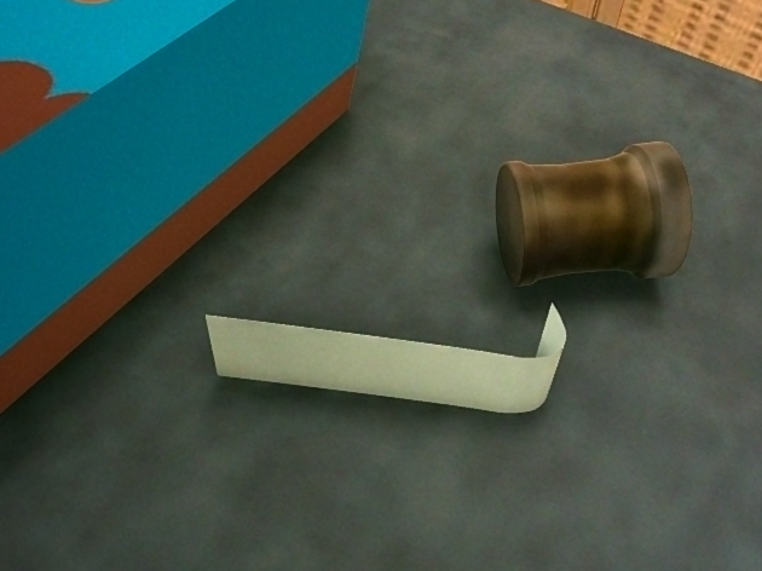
To grasp the dark brown stopper located at (644, 211), what opening width is needed?
2.3 centimetres
Length of the dark brown stopper located at (644, 211)?
4.1 centimetres
How far off is the dark brown stopper located at (644, 211) from whoever took this picture?
15.8 centimetres
